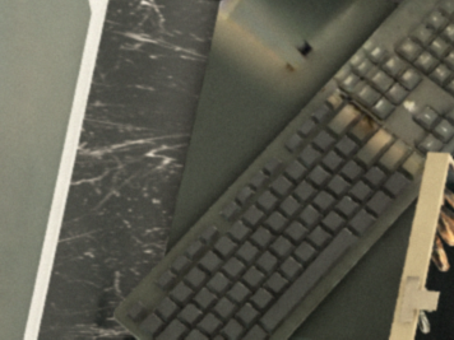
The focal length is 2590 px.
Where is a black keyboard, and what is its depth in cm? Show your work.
Location: (311, 184)
Edges: (274, 140), (378, 237)
Size in the image = sqrt((378 - 274)**2 + (237 - 140)**2) = 142 px
Real size ~ 13.1 cm
Distance from the camera = focal length * real size / size in the image = 2590 * 13.1 / 142 = 238.9 cm
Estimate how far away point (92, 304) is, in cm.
233.4
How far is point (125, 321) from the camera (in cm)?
228.0
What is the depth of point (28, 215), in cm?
179.1
